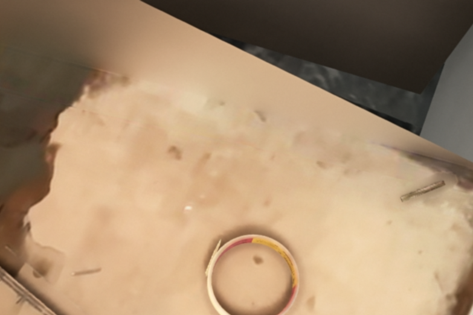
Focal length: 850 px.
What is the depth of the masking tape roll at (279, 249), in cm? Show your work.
Actual size ≈ 8.7 cm
Edges: (207, 288), (298, 273)
Size in the image = √((298 - 207)² + (288 - 273)²) = 92 px
Distance from the camera = focal length · actual size / size in the image = 850 · 8.7 / 92 = 80.4 cm
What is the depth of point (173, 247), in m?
0.819
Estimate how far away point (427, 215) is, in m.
0.850
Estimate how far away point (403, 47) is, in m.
1.365
